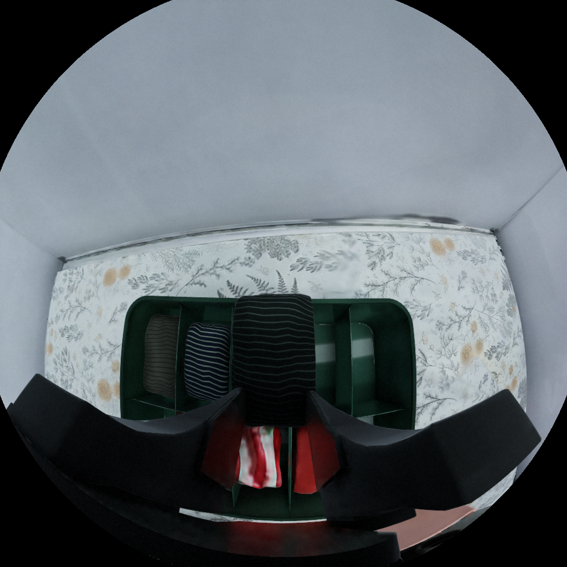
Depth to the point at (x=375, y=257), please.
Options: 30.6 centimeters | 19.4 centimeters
30.6 centimeters
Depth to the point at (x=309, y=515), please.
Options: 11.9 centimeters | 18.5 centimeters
11.9 centimeters
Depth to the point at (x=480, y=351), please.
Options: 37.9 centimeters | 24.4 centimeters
24.4 centimeters
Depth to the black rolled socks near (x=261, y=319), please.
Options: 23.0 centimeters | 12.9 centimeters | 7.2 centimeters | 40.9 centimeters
12.9 centimeters
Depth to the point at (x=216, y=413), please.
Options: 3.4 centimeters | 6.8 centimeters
6.8 centimeters
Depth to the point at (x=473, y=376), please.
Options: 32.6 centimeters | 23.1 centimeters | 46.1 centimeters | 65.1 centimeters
23.1 centimeters
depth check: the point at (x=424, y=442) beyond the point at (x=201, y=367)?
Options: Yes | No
No
